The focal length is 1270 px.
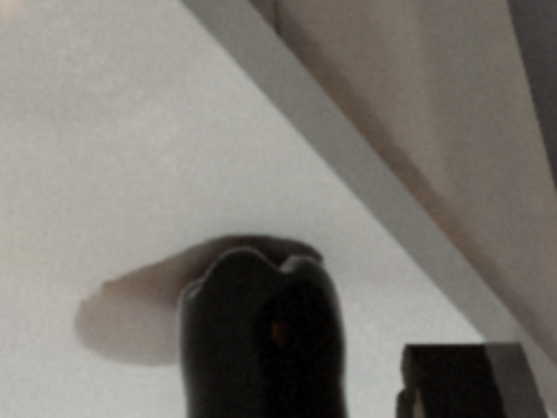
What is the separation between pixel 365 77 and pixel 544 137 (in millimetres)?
402

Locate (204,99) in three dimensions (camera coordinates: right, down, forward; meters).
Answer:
(-0.024, -0.036, 0.418)

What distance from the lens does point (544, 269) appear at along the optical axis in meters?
0.80

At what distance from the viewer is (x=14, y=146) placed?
0.43 metres

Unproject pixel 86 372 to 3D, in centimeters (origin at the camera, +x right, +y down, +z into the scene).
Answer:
(-8.3, 7.0, 54.2)

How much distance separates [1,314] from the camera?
0.50 metres

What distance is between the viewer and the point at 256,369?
0.43m

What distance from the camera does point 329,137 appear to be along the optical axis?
46.2 cm

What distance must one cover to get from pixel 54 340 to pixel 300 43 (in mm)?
161

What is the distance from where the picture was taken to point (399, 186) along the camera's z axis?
0.52m

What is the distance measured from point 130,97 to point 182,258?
89 mm

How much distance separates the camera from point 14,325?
511 millimetres

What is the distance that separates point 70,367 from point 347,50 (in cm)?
19.4

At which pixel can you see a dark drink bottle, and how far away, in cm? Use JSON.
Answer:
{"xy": [244, 381], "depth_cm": 43.3}

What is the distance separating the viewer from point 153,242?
475mm
